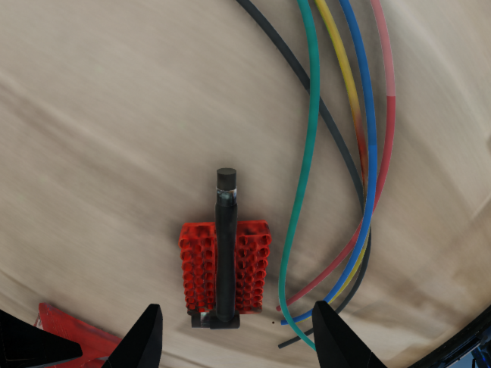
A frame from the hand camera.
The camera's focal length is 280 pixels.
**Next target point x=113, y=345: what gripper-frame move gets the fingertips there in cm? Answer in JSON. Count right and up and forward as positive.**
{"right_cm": -10.4, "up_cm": -12.5, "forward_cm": 4.4}

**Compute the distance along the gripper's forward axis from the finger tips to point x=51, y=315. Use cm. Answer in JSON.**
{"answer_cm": 4.6}

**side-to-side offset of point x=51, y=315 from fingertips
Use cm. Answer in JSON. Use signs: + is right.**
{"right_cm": -15.5}

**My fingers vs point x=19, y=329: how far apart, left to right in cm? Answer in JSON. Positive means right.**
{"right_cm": -15.3}

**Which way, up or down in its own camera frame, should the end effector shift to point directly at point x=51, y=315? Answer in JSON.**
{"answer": "down"}

